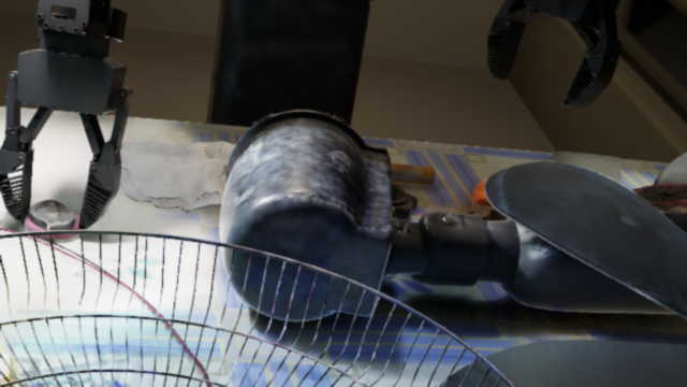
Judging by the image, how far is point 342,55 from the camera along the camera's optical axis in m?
1.522

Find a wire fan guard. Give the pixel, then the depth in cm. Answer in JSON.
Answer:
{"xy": [139, 317], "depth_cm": 90.0}

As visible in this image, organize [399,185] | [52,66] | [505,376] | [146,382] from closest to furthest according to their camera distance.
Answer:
1. [505,376]
2. [146,382]
3. [52,66]
4. [399,185]

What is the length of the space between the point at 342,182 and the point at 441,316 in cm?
15.7

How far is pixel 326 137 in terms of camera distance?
1027 millimetres

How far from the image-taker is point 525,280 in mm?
1038

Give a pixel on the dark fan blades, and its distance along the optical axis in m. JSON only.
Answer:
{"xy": [644, 247], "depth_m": 0.978}

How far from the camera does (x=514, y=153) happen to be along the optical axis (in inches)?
57.22

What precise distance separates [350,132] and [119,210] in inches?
9.10

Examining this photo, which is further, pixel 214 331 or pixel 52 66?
pixel 52 66

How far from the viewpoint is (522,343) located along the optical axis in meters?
1.019

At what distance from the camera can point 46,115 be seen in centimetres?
105.5

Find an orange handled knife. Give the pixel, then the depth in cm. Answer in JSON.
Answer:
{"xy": [418, 174], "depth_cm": 129.6}

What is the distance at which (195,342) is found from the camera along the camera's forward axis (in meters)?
0.937

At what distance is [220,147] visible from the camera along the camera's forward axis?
1265mm

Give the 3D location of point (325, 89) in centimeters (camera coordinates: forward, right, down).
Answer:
(153.7, -2.2, -12.9)

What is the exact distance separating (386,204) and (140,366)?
23.6cm

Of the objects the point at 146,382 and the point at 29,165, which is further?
the point at 29,165

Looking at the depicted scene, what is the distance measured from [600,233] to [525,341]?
10.9 centimetres

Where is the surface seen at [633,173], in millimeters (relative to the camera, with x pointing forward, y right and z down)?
(1453, 342, -23)
